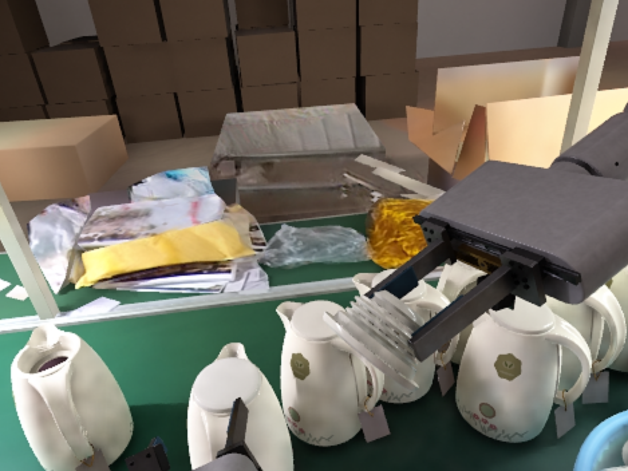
In the depth comparison of the white pitcher at (512, 361) and pixel (218, 297), the closer one is the white pitcher at (512, 361).
From where the picture was taken, the clear bag at (336, 248) is about 1.16 m away.
Along the camera's viewing axis, pixel (217, 418) is 0.52 m out.
With pixel (571, 208) set to zero depth, pixel (15, 221) sits at 0.59 m.
The range from the camera to pixel (492, 341) is 0.64 m.
The camera is separated from pixel (442, 225) by 0.38 m.
Going straight from the clear bag at (336, 248) to the white pitcher at (512, 361) covers 0.59 m.
Judging by eye, pixel (351, 360) is 0.64 m from the camera.
